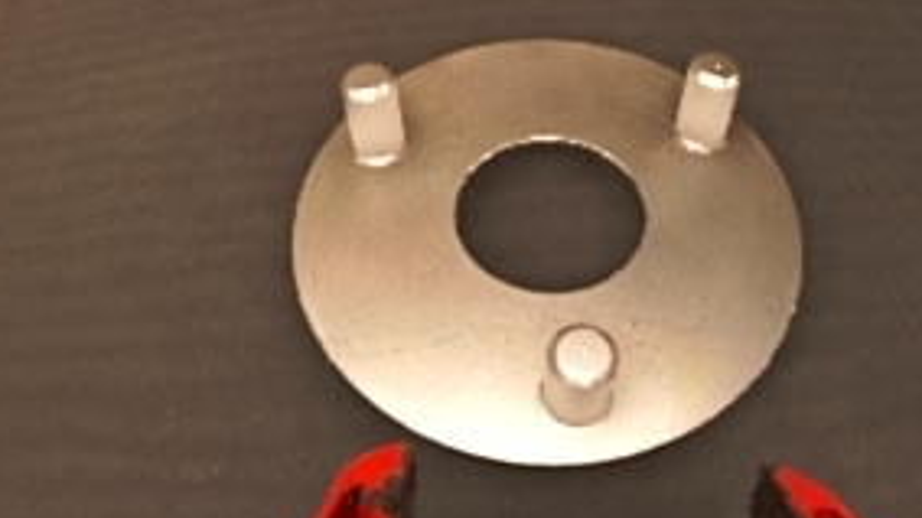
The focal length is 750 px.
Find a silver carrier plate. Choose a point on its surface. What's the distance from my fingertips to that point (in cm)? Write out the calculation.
Where the fingertips would meet: pixel (596, 479), depth ~ 9.8 cm
Silver carrier plate: pixel (679, 171), depth ~ 20.5 cm
Forward = object depth - fingertip depth = 20.5 - 9.8 = 10.7 cm
Right of the fingertips ~ 3.2 cm
Down from the fingertips ~ -5.3 cm
Straight-line distance = sqrt(forward**2 + right**2 + down**2) = sqrt(10.7**2 + 3.2**2 + (-5.3)**2) = 12.4 cm
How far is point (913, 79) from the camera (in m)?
0.24
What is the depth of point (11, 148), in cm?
21.9
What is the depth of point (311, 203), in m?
0.20
